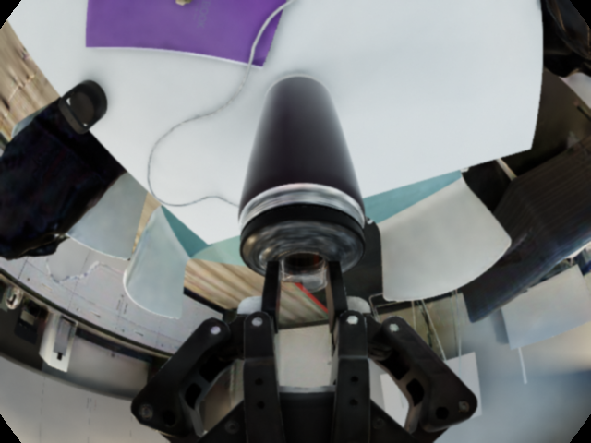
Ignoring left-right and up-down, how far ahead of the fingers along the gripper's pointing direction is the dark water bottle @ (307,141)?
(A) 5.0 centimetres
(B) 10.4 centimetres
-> A
